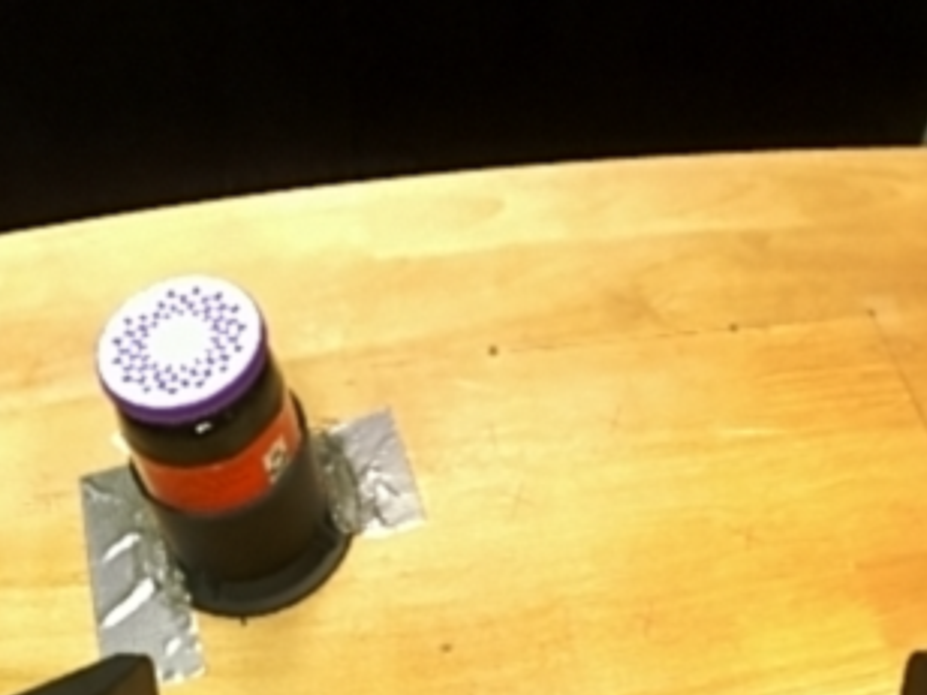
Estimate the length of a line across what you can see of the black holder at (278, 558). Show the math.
Real size ~ 7.7 cm
Edge pixels: (170, 550), (324, 483)
Apparent size = sqrt((324 - 170)**2 + (550 - 483)**2) = 168 px
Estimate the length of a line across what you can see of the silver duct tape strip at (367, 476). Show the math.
Real size ~ 4.1 cm
Edge pixels: (328, 489), (405, 465)
Apparent size = sqrt((405 - 328)**2 + (489 - 465)**2) = 81 px
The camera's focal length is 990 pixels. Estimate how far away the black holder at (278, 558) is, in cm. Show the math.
Depth = focal length * real size / apparent size = 990 * 7.7 / 168 = 45.4 cm
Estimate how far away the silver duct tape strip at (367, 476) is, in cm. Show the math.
Depth = focal length * real size / apparent size = 990 * 4.1 / 81 = 50.1 cm
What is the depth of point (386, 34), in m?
0.829
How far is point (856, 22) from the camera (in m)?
0.803
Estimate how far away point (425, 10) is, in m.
0.802
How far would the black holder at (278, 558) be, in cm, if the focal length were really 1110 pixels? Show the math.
Depth = focal length * real size / apparent size = 1110 * 7.7 / 168 = 50.9 cm
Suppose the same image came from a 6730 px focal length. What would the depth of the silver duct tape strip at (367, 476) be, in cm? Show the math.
Depth = focal length * real size / apparent size = 6730 * 4.1 / 81 = 340.7 cm
